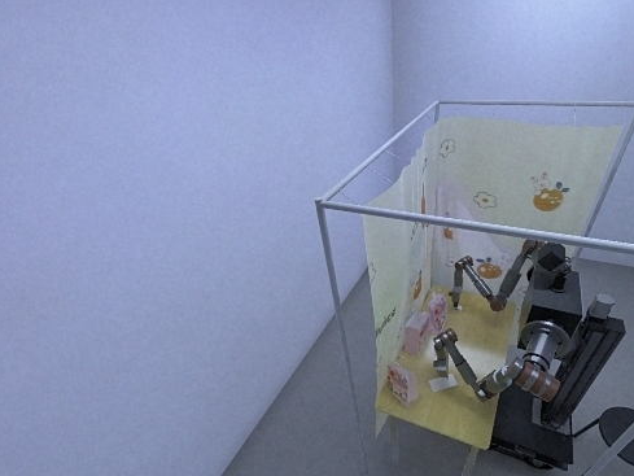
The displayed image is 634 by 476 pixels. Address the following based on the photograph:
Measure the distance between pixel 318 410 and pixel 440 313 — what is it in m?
1.227

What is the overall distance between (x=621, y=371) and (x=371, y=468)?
2.053m

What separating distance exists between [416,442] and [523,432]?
69.7 cm

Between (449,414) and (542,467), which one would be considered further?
(542,467)

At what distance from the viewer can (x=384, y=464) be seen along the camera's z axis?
1797mm

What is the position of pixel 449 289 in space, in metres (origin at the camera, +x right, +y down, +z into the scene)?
(0.944, 0.411, 2.048)

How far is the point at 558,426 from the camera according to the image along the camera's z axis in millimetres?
1430

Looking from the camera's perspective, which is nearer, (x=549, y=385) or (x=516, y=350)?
(x=549, y=385)

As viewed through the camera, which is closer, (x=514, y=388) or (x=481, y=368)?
(x=481, y=368)

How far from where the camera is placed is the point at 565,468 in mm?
1327

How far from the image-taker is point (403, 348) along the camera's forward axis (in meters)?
1.706

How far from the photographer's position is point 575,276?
1193 millimetres

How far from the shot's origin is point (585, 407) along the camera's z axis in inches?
70.31

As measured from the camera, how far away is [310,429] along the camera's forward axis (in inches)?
83.11

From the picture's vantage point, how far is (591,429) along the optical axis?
1662 millimetres

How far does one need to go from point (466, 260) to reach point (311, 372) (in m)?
1.584

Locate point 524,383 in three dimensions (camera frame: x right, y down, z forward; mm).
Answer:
(720, 520, 919)
